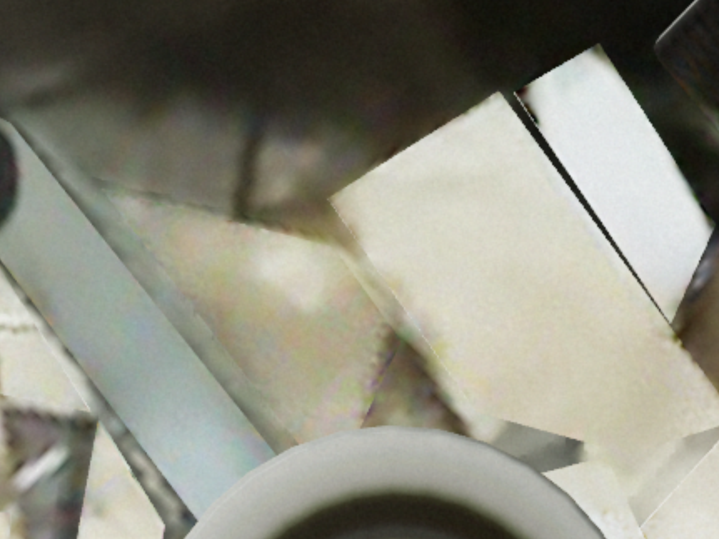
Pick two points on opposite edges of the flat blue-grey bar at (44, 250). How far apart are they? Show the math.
Actual span: about 1.7 cm
Opposite edges: (13, 275), (86, 217)
Span in pixels = sqrt((86 - 13)^2 + (275 - 217)^2) = 93 px
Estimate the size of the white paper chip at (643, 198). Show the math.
Actual span: about 4.5 cm
Opposite edges: (556, 68), (693, 273)
Span in pixels = sqrt((693 - 556)^2 + (273 - 68)^2) = 247 px
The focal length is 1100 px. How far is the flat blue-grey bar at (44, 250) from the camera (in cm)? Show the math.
Depth = focal length * actual span / span in pixels = 1100 * 1.7 / 93 = 20.1 cm
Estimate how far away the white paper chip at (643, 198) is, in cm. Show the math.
Depth = focal length * actual span / span in pixels = 1100 * 4.5 / 247 = 20.0 cm
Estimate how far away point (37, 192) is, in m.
0.202
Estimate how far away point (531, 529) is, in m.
0.110
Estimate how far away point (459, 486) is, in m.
0.110
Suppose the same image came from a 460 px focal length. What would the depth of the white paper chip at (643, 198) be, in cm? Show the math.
Depth = focal length * actual span / span in pixels = 460 * 4.5 / 247 = 8.4 cm
